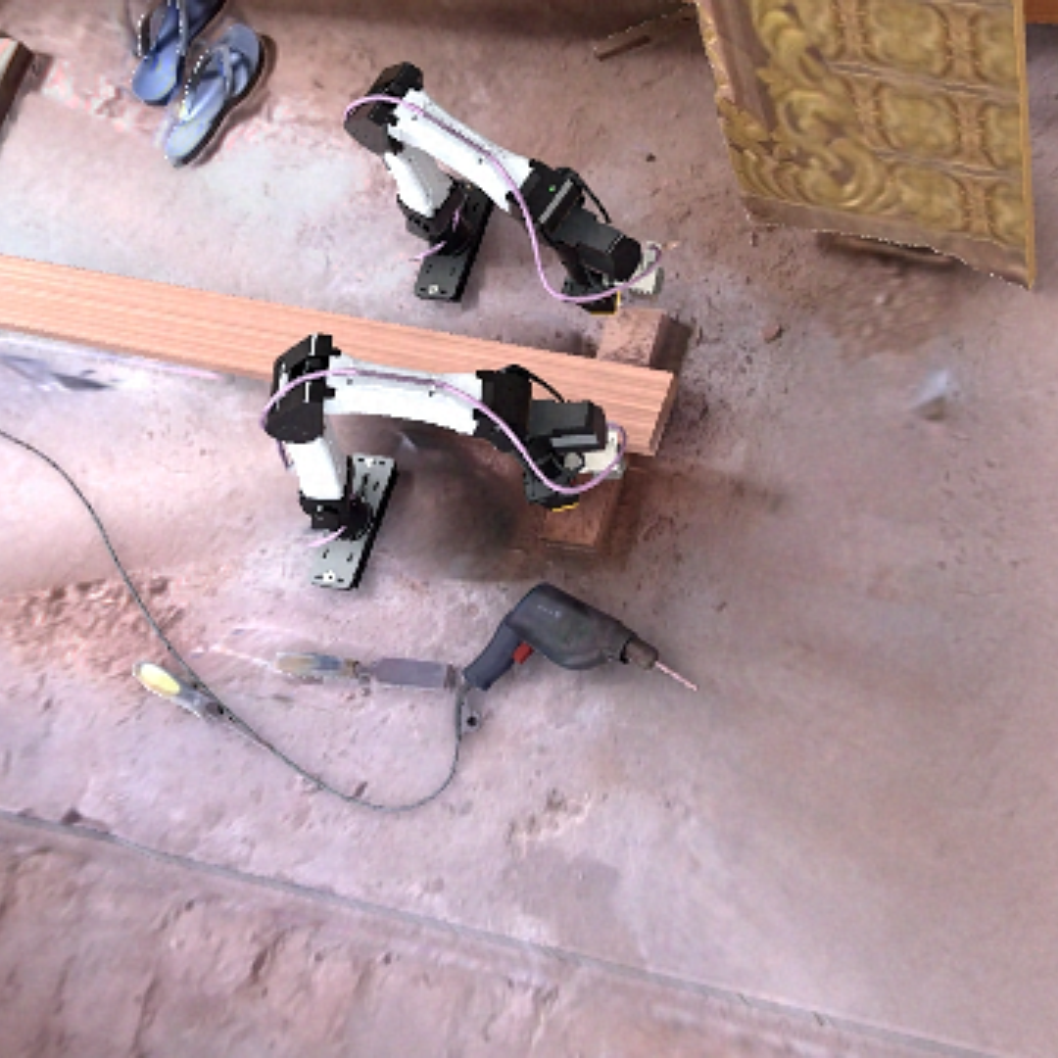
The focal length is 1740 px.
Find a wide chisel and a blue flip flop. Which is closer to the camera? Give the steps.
Wide chisel: pixel (409, 674), depth ~ 233.7 cm
Blue flip flop: pixel (210, 101), depth ~ 283.2 cm
Compare the depths: 233.7 < 283.2
Closer: wide chisel
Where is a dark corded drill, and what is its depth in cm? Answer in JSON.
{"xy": [571, 630], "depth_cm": 224.8}
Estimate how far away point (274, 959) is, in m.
2.288
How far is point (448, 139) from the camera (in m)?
2.153
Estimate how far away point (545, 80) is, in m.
2.696
